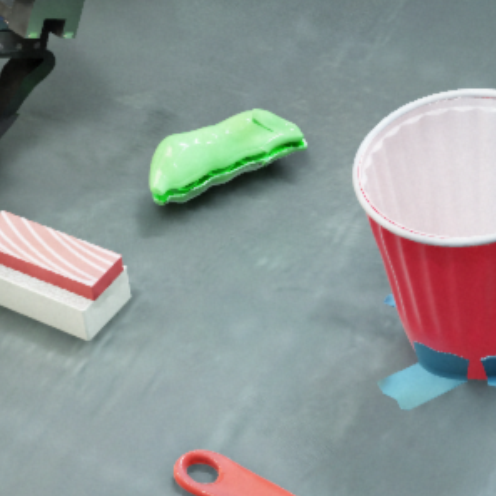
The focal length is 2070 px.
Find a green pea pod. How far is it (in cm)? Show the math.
Pixel: (258, 134)
Opposite edges: (150, 171), (283, 118)
Size in the image = √((283 − 150)² + (171 − 118)²) = 143 px
True size ≈ 7.7 cm
Depth = focal length × true size ÷ size in the image = 2070 × 7.7 ÷ 143 = 111.5 cm
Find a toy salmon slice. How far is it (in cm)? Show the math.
Pixel: (25, 239)
Opposite edges: (38, 280), (58, 230)
Size in the image = √((58 − 38)² + (280 − 230)²) = 54 px
True size ≈ 2.8 cm
Depth = focal length × true size ÷ size in the image = 2070 × 2.8 ÷ 54 = 107.3 cm
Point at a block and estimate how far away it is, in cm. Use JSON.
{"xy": [27, 298], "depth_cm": 103.9}
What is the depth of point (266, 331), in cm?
102.4
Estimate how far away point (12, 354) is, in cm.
103.5
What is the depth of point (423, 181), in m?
0.97
